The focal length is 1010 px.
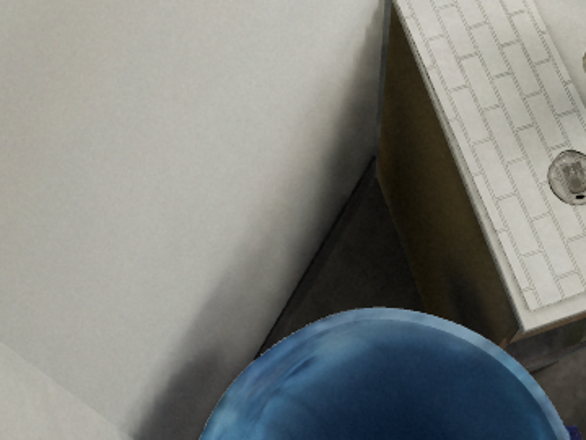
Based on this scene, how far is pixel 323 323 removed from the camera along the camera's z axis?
152.6 centimetres

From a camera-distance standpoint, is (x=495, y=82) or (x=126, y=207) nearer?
(x=126, y=207)

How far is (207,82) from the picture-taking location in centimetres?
116.2

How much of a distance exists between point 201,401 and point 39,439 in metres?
0.908

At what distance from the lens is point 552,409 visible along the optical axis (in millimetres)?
1458

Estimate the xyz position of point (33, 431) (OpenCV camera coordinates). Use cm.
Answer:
(-24.9, 20.4, 102.6)

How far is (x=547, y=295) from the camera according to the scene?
1476mm

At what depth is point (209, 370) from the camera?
1.876m

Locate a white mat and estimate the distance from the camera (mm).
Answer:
(492, 8), 1647 mm

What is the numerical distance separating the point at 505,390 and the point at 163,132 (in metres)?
0.736

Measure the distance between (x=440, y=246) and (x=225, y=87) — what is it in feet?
2.845

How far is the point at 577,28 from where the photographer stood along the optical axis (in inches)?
64.38

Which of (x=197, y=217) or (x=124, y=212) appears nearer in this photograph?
(x=124, y=212)

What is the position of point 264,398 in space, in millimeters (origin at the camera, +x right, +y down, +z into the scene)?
(-42, 276, 1590)

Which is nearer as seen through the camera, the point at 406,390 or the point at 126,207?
the point at 126,207

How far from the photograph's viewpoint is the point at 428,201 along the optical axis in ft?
6.407

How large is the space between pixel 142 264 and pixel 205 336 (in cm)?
48.7

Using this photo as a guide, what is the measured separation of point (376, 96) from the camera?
2.073 m
